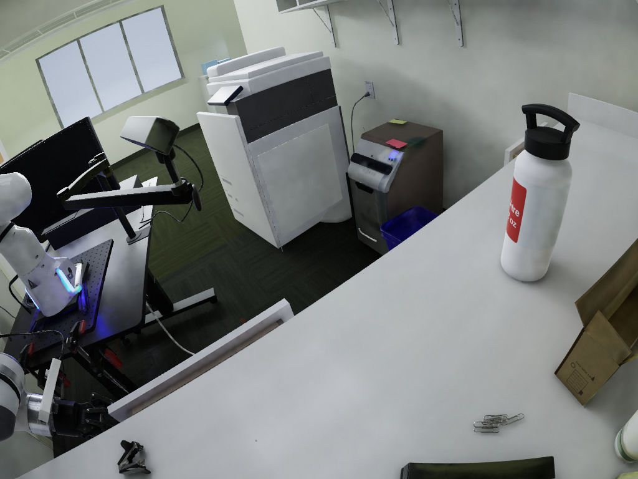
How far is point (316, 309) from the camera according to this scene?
1.745 ft

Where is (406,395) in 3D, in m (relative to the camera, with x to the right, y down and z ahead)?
(0.112, 0.200, 0.381)

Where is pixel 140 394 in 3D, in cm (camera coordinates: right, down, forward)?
(-32.8, 28.5, 50.1)

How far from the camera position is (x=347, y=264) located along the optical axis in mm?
1902

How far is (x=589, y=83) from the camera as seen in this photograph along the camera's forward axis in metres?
0.875

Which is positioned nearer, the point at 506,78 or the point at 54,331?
the point at 54,331

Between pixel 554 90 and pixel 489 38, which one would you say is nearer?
pixel 554 90

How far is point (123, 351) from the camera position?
1645mm

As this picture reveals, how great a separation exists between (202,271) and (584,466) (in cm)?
217.4

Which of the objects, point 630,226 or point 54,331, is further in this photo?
point 54,331

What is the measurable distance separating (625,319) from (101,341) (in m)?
1.068

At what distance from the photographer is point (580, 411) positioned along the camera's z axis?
28.5 cm

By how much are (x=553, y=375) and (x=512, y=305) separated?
0.135 meters

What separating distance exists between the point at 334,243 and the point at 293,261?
0.931 feet

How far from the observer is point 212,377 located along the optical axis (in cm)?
45.6

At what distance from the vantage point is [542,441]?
0.278 metres

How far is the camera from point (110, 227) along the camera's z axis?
1.142 metres
